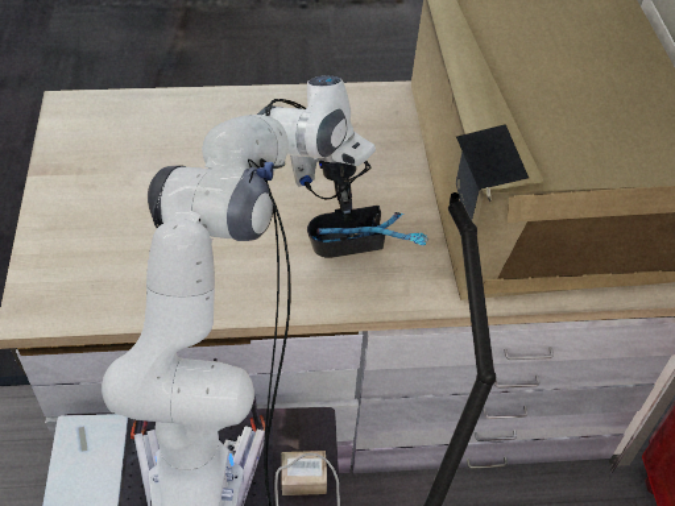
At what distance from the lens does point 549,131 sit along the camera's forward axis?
1.861 meters

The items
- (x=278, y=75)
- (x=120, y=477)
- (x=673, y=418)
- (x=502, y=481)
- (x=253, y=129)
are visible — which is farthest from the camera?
(x=278, y=75)

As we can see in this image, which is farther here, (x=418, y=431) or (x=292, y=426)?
(x=418, y=431)

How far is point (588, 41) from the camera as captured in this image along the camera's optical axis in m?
2.095

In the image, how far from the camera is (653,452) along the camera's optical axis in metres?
2.434

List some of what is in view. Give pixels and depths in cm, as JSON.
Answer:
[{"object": "drawer", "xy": [607, 401], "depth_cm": 227.2}]

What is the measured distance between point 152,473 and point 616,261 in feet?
3.592

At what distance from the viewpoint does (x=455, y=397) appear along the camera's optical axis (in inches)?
86.29

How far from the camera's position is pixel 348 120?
1.830 m

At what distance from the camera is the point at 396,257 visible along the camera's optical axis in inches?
80.24

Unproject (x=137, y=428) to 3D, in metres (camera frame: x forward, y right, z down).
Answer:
(1.844, -0.424, 0.373)

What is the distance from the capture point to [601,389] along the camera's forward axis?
2.221 m

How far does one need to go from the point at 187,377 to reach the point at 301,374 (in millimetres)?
655

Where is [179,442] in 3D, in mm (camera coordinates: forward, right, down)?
(1526, -276, 332)

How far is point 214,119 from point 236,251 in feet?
1.531

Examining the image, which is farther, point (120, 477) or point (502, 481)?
point (502, 481)

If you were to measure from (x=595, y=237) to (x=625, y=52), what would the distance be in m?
0.515

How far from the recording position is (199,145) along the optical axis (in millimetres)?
2257
